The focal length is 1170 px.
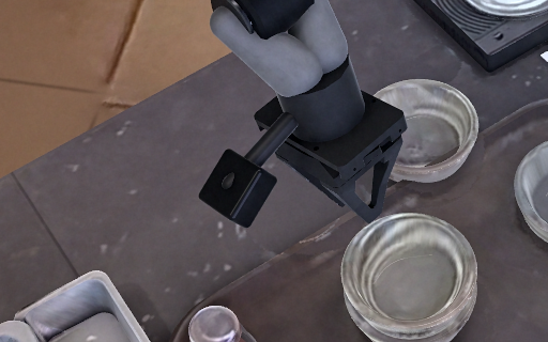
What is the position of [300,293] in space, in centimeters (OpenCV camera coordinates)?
(2.2, 10.2, 96.9)

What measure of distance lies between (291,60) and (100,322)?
321mm

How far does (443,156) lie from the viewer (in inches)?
40.01

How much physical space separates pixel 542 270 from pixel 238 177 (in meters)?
0.298

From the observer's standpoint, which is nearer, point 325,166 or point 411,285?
point 325,166

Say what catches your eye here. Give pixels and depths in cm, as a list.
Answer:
- black scale [503, 34]: 107.5 cm
- round glass dish [395, 269]: 93.1 cm

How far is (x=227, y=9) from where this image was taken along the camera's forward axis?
779 mm

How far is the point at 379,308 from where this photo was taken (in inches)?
35.87

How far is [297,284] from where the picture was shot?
97.4cm

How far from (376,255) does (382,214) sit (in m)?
0.073

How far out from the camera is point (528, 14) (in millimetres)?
1080

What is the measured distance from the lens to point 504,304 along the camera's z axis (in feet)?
3.086

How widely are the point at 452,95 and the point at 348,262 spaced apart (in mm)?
211

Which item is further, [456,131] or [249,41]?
[456,131]

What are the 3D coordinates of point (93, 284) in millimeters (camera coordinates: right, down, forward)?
(-147, 93, 953)

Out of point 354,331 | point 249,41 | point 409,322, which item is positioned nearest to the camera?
point 249,41

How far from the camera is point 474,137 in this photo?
1003 mm

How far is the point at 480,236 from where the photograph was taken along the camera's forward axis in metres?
0.980
